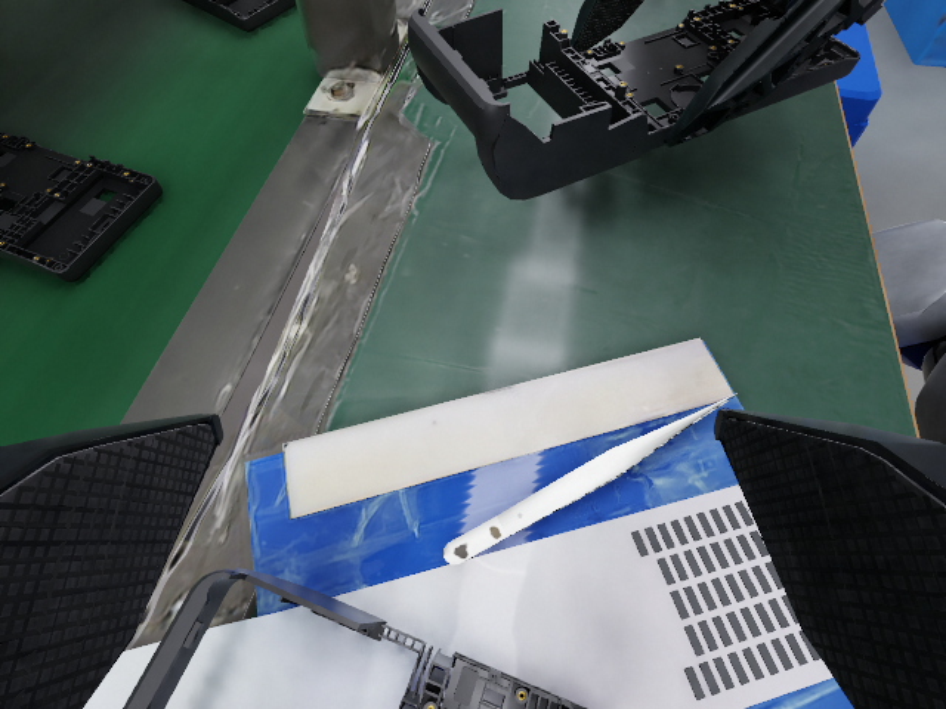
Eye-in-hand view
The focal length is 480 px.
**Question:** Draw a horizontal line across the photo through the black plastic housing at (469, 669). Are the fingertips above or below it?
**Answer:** The fingertips appear above the black plastic housing at (469, 669) in the photo.

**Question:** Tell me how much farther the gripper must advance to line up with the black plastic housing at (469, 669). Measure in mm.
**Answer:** Roughly 32 millimeters ahead of the tips.

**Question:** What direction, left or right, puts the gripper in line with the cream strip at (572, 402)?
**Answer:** I'd say right.

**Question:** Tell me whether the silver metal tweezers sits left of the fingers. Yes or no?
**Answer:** No

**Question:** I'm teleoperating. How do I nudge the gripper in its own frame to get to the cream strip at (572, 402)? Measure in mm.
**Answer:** Move 43 millimeters to the right, 62 millimeters down and 113 millimeters forward.

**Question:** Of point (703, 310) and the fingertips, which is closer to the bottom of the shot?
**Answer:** The fingertips are nearer the bottom of the shot than point (703, 310).

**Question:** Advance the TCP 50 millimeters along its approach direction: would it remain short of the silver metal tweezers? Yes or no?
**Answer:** Yes

